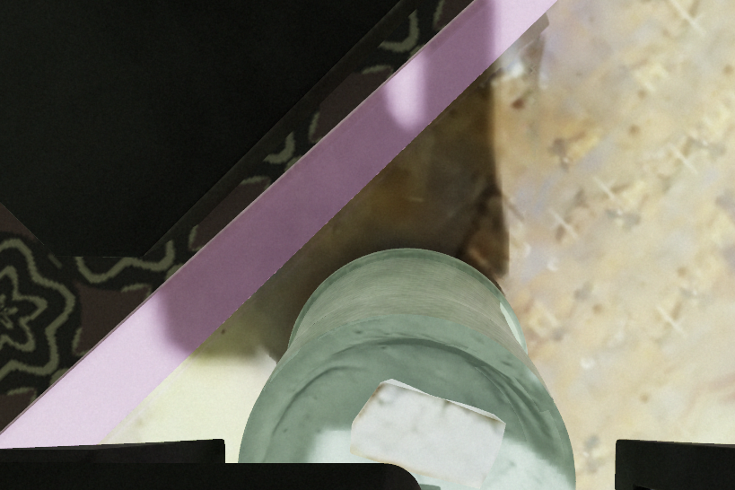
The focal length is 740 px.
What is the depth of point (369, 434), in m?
0.166
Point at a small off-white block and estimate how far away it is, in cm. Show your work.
Position in the image: (450, 433)
Edge pixels: (359, 412), (496, 457)
Size in the image = sqrt((496 - 359)^2 + (457 - 412)^2) = 144 px
True size: about 3.3 cm
Depth = focal length * true size / size in the image = 740 * 3.3 / 144 = 17.0 cm
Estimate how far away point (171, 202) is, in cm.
74.5
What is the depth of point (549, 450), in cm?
17.0
